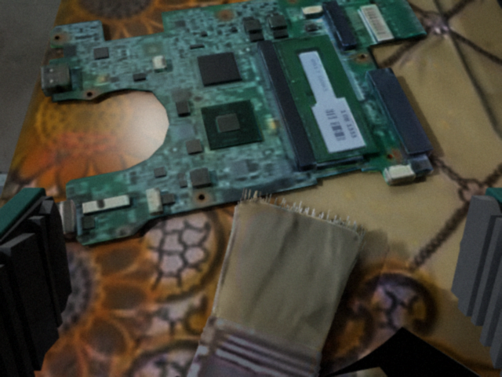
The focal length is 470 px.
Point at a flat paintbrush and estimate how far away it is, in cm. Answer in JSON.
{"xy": [271, 283], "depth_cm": 15.6}
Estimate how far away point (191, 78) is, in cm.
21.6
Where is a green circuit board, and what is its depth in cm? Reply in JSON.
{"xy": [215, 89], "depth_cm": 21.3}
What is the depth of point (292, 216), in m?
0.169
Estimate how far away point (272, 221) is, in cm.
16.8
